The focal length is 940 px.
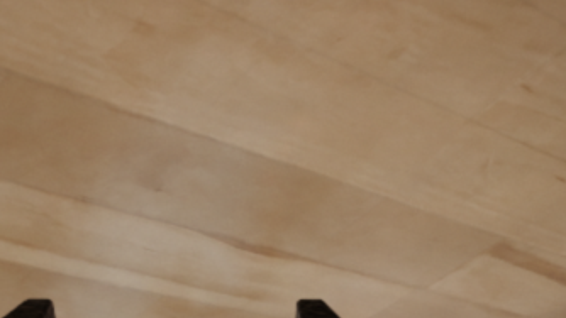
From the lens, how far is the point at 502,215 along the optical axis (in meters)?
0.378

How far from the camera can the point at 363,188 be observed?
0.342m

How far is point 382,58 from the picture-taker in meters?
0.283

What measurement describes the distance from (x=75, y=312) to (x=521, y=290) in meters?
0.204

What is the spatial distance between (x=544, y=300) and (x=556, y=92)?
0.171m

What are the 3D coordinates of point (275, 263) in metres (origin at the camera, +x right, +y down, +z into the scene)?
(-0.003, 0.042, 0.375)

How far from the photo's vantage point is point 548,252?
41.4cm

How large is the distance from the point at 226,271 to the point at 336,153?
8.2 centimetres

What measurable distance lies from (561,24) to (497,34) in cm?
2.0

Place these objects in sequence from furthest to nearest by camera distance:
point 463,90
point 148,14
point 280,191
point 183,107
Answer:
point 280,191 → point 463,90 → point 183,107 → point 148,14

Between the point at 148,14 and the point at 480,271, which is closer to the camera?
the point at 148,14

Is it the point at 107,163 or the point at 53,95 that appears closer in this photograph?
the point at 53,95

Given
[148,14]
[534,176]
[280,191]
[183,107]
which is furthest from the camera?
[534,176]

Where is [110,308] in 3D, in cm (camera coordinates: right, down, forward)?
(-7.0, 6.1, 38.1)

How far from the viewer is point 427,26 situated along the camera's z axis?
275mm

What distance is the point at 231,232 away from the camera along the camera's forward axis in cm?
34.9

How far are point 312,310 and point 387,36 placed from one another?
150mm

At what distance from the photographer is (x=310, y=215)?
35.0cm

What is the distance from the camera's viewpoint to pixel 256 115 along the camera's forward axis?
29.4 centimetres

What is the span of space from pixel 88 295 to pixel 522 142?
0.574 ft

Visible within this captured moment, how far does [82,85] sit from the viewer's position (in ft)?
0.874

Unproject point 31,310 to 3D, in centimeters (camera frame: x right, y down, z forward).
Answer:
(-3.7, 2.2, 13.6)

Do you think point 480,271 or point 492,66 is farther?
point 480,271
